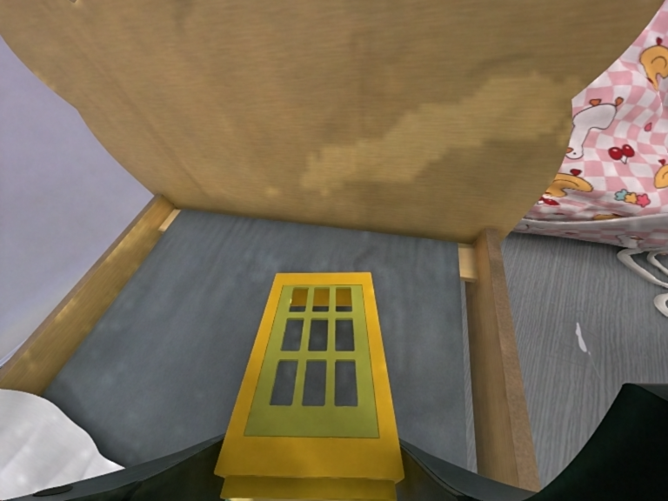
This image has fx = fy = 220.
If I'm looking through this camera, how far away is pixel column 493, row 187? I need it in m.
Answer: 0.151 meters
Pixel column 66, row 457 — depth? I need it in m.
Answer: 0.147 meters
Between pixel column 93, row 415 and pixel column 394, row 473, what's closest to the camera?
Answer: pixel column 394, row 473
